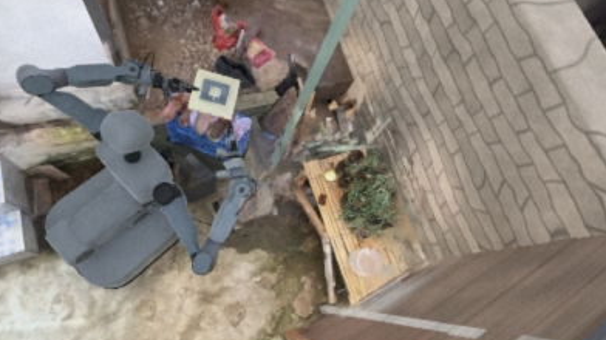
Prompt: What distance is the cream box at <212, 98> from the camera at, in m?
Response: 1.60

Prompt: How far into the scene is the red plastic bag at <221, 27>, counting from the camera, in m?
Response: 2.11

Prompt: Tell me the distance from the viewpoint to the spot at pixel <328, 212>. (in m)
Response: 2.10

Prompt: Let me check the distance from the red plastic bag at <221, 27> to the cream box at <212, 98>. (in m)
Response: 0.73

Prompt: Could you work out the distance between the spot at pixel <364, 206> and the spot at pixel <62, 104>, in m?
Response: 1.54

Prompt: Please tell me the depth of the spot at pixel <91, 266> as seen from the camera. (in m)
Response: 1.81

